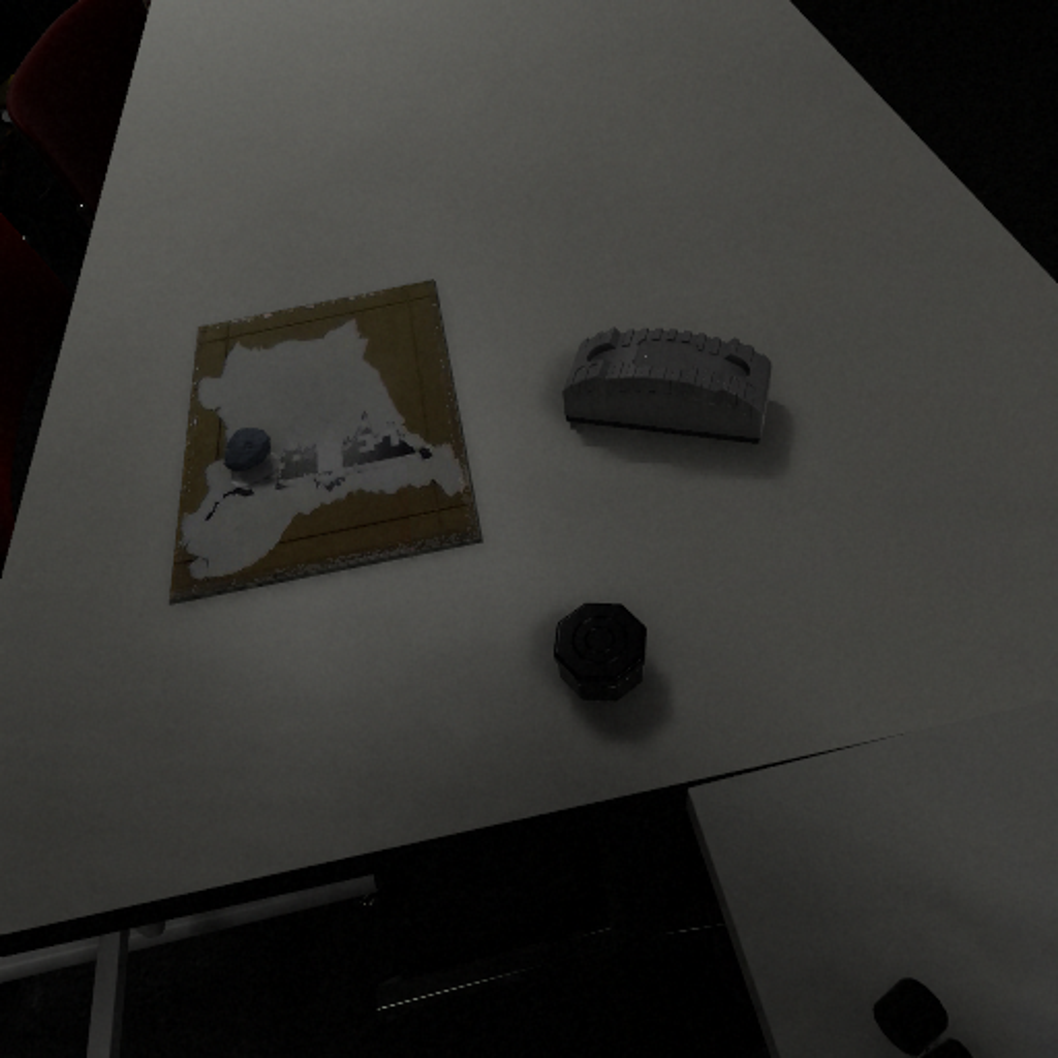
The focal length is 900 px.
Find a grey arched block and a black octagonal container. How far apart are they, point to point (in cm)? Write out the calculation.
Grey arched block: at (695, 401), depth ≈ 60.3 cm
Black octagonal container: at (589, 664), depth ≈ 49.4 cm
Offset across the image ≈ 17.8 cm
Depth offset = 60.3 − 49.4 = 10.9 cm
Distance = √(offset across the image² + depth offset²) = √(17.8² + 10.9²) = 20.9 cm
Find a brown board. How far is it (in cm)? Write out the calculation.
Location: (348, 441)
Edges: (184, 465), (458, 410)
Apparent size = √((458 − 184)² + (465 − 410)²) = 279 px
Physical size ≈ 20.7 cm
Distance from the camera = focal length × physical size ÷ apparent size = 900 × 20.7 ÷ 279 = 66.8 cm
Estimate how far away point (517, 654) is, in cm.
53.5
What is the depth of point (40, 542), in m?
0.64
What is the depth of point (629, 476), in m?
0.61
